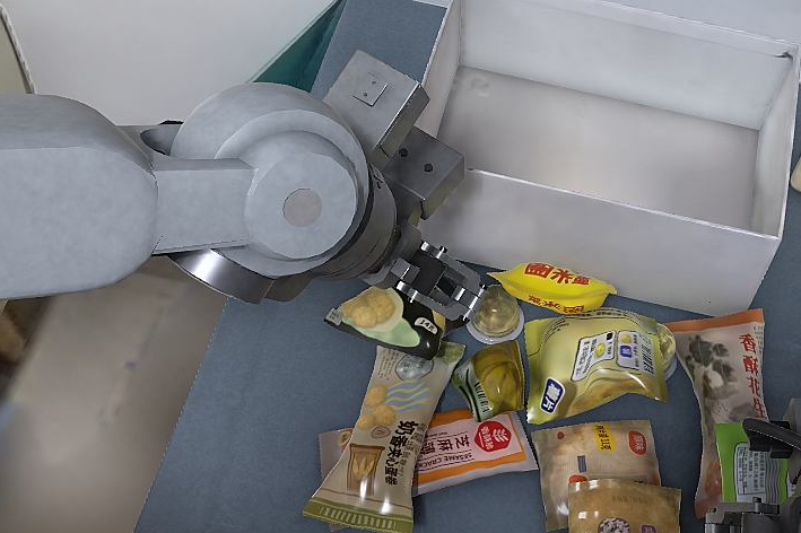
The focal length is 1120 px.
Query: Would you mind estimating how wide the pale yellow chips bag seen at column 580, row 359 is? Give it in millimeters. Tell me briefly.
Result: Approximately 73 mm.
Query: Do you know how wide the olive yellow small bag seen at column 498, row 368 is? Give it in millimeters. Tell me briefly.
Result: That'd be about 53 mm.
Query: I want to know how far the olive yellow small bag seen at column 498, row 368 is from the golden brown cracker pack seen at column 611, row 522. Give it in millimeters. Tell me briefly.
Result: About 141 mm apart.
